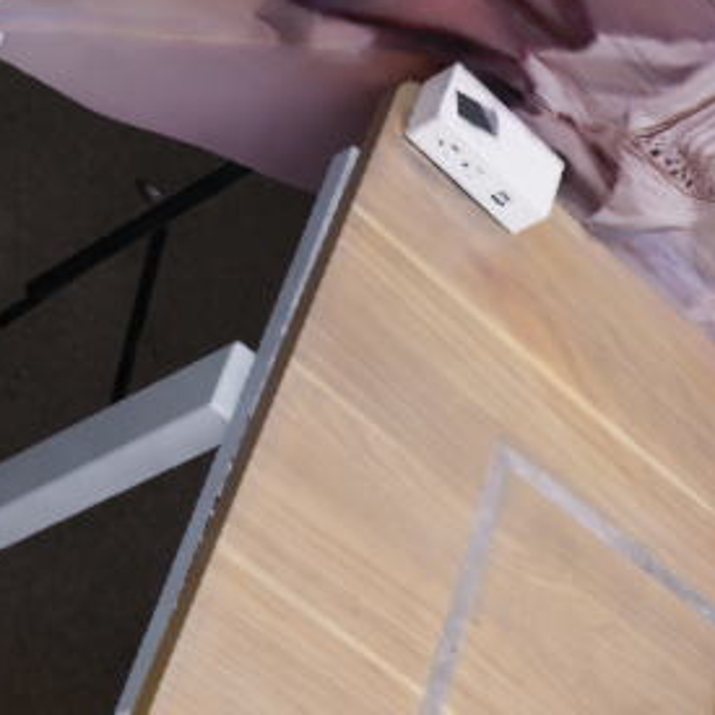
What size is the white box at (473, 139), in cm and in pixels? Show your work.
True size ≈ 15.2 cm
Opposite edges: (421, 90), (548, 211)
Size in pixels = √((548 - 421)² + (211 - 90)²) = 175 px
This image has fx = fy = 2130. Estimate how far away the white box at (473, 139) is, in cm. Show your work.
Distance from the camera = focal length × true size / size in pixels = 2130 × 15.2 / 175 = 185.0 cm
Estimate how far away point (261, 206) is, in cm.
290.0
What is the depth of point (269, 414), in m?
1.602
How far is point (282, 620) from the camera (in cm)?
154.1
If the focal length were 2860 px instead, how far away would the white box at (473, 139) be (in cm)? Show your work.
Distance from the camera = focal length × true size / size in pixels = 2860 × 15.2 / 175 = 248.4 cm
